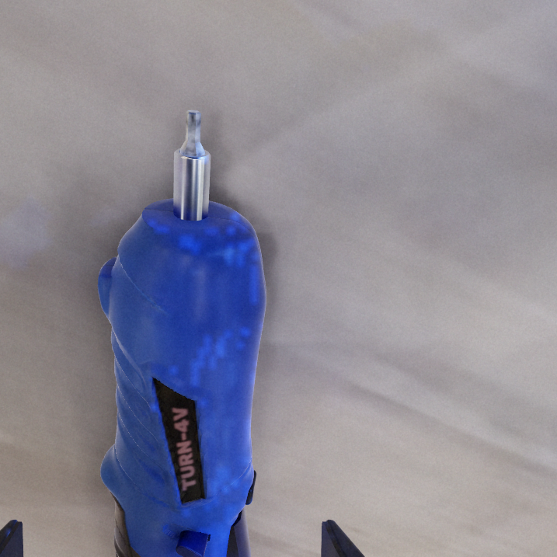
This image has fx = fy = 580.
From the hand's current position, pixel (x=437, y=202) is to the right.
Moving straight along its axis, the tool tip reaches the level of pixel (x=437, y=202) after 5.3 cm.
